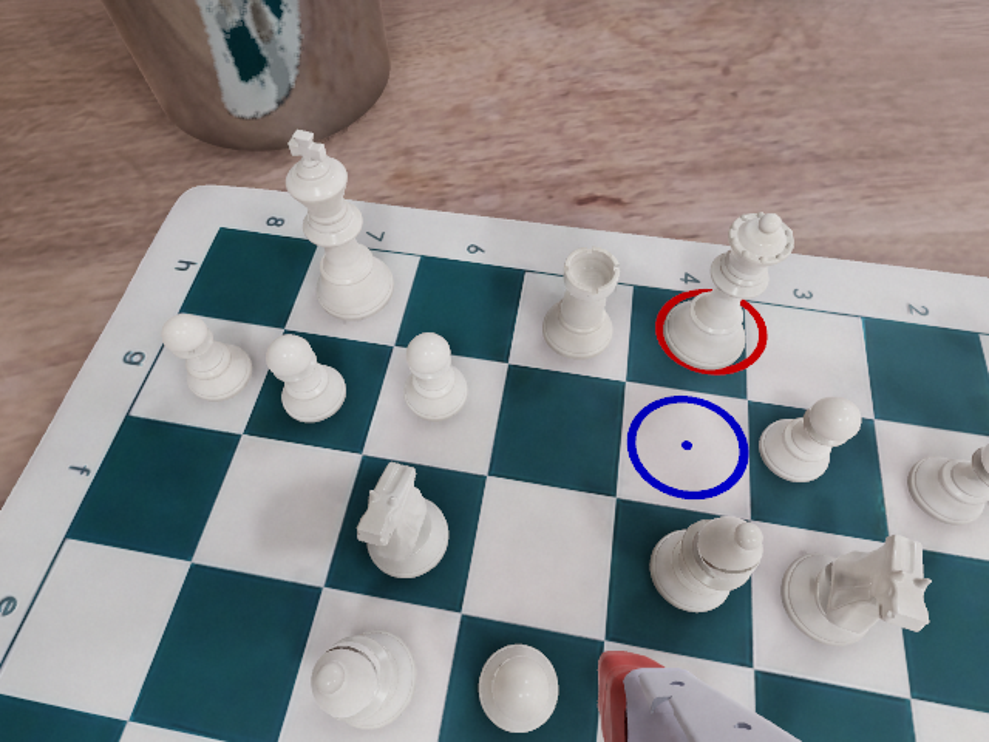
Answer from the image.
camera-nearest of the white pawn near (516,693) and the white rook ... The white pawn
gripper opening for the white pawn near (516,693) ... 19 mm
the white knight near (876,586) distance from viewpoint ... 129 mm
